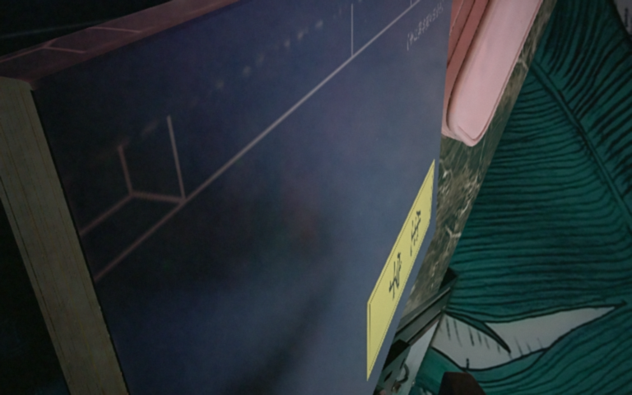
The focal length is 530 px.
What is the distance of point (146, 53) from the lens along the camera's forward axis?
0.153ft

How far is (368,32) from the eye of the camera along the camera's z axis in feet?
0.349

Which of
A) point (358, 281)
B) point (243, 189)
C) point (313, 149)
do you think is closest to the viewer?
point (243, 189)

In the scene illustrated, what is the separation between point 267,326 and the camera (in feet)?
0.269

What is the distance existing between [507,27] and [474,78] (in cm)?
3.6

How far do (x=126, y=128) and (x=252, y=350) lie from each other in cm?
4.4

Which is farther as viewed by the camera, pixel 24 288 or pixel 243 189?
pixel 24 288

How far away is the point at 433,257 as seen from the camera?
0.459m

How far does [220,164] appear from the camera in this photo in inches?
2.42

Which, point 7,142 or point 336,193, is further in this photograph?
point 336,193

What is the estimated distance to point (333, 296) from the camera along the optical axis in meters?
0.114

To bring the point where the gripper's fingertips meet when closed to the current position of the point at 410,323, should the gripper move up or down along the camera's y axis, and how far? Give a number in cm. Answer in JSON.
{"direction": "down", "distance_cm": 8.1}

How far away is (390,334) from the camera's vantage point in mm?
185

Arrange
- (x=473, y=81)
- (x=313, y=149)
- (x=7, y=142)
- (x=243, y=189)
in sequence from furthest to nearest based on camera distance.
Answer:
(x=473, y=81) > (x=313, y=149) > (x=243, y=189) > (x=7, y=142)

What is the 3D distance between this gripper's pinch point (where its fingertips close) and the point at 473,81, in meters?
0.188

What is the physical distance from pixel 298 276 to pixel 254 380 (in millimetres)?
19

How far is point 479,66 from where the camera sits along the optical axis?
244 mm

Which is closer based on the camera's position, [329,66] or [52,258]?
[52,258]

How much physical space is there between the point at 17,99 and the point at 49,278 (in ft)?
0.058

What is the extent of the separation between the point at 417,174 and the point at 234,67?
0.439 feet

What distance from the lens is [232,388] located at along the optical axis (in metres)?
0.074

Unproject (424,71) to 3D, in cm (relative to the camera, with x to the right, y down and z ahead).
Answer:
(3.4, -4.0, 16.8)

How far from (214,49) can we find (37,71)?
0.85 inches

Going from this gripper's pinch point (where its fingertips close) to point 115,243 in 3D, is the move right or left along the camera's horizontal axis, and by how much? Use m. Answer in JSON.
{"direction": "left", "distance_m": 0.016}

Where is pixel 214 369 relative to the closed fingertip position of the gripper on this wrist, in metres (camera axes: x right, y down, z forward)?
(-0.012, -0.015, -0.031)

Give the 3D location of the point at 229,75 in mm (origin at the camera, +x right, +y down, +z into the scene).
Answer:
(-10, -14, 60)

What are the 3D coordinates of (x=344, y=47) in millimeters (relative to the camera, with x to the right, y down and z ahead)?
(5, -27, 95)
